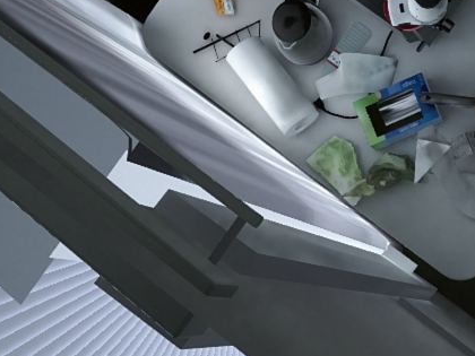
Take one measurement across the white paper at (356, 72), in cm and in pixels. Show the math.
Actual size ≈ 20.7 cm
Edges: (320, 77), (396, 67)
Size in pixels = sqrt((396 - 320)^2 + (77 - 67)^2) = 77 px
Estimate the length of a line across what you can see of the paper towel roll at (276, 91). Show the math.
Actual size ≈ 28.6 cm
Edges: (238, 43), (305, 128)
Size in pixels = sqrt((305 - 238)^2 + (128 - 43)^2) = 108 px
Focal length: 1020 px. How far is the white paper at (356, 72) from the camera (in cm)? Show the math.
Depth = focal length * actual size / size in pixels = 1020 * 20.7 / 77 = 274.2 cm
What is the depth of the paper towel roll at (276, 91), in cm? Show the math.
Depth = focal length * actual size / size in pixels = 1020 * 28.6 / 108 = 270.1 cm
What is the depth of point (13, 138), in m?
1.097
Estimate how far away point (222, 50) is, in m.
2.854
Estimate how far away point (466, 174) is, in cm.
267.1
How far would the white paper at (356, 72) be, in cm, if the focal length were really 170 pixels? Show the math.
Depth = focal length * actual size / size in pixels = 170 * 20.7 / 77 = 45.7 cm
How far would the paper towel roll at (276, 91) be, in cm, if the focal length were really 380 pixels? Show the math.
Depth = focal length * actual size / size in pixels = 380 * 28.6 / 108 = 100.6 cm
